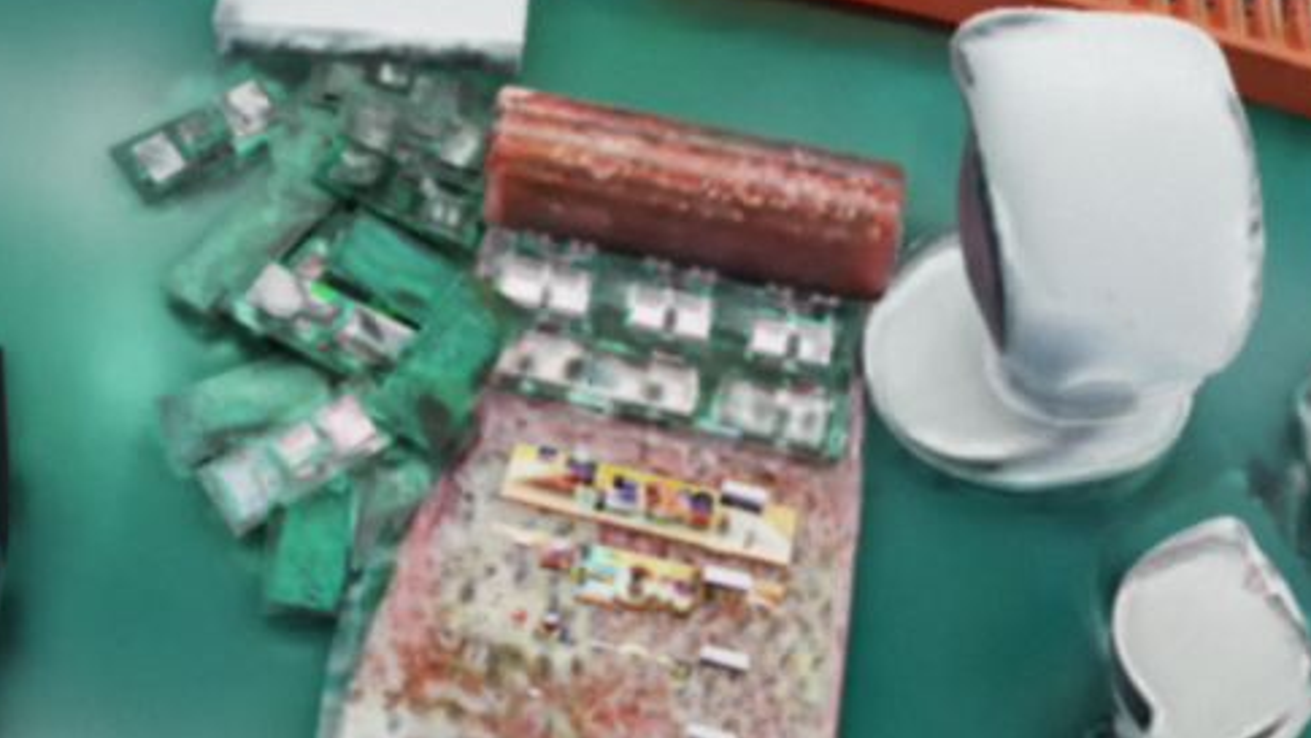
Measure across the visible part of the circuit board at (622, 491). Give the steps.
Real size ~ 10.2 cm
Endpoints: (511, 464), (791, 532)
Apparent size = sqrt((791 - 511)**2 + (532 - 464)**2) = 288 px
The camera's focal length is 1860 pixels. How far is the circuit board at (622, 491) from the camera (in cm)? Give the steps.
Depth = focal length * real size / apparent size = 1860 * 10.2 / 288 = 65.9 cm
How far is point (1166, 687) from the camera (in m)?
0.58
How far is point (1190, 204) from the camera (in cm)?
55.5
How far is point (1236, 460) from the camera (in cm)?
70.3
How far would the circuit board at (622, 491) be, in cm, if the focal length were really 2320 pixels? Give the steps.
Depth = focal length * real size / apparent size = 2320 * 10.2 / 288 = 82.2 cm
